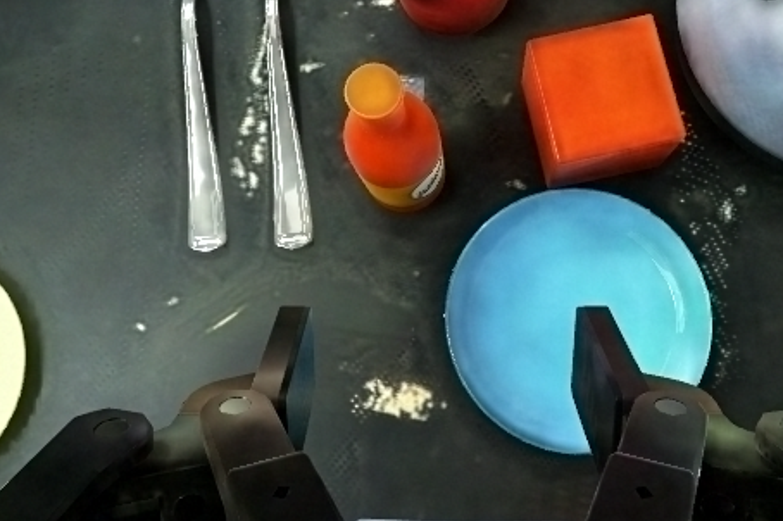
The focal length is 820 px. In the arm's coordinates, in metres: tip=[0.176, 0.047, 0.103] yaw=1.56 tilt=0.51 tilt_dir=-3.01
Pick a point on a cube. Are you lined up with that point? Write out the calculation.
Cube: pixel (583, 128)
Going straight down, the gripper lands at: (458, 345)
Error right in the picture ~ 0.046 m
Error up in the picture ~ 0.075 m
Picture right, in the arm's axes = (cos(yaw), sin(yaw)) = (cos(1.56), sin(1.56)) = (0.011, 1.000)
Picture up, in the arm's axes = (-sin(yaw), cos(yaw)) = (-1.000, 0.011)
Move = error right * picture right + error up * picture up = 0.046 * (0.011, 1.000) + 0.075 * (-1.000, 0.011) = (-0.074, 0.047) m
New position = tip + move = (0.176, 0.047) + (-0.074, 0.047) = (0.102, 0.094) m
Distance to move = sqrt((-0.074)**2 + 0.047**2) = 0.088 m
Lined up (within 0.02 m)? 0.088 >= 0.02, so no
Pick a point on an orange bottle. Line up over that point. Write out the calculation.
Orange bottle: pixel (418, 171)
Going straight down, the gripper lands at: (458, 345)
Error right in the picture ~ -0.012 m
Error up in the picture ~ 0.057 m
Picture right, in the arm's axes = (cos(yaw), sin(yaw)) = (cos(1.56), sin(1.56)) = (0.011, 1.000)
Picture up, in the arm's axes = (-sin(yaw), cos(yaw)) = (-1.000, 0.011)
Move = error right * picture right + error up * picture up = -0.012 * (0.011, 1.000) + 0.057 * (-1.000, 0.011) = (-0.057, -0.011) m
New position = tip + move = (0.176, 0.047) + (-0.057, -0.011) = (0.119, 0.036) m
Distance to move = sqrt((-0.057)**2 + (-0.011)**2) = 0.058 m
Lined up to begin with (within 0.02 m)? 0.058 >= 0.02, so no
